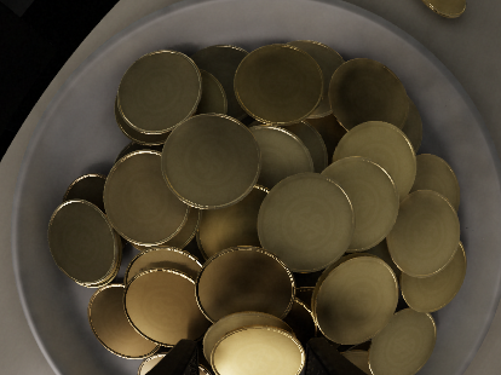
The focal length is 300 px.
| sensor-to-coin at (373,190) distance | 9.8 centimetres |
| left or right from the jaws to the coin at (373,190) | right |
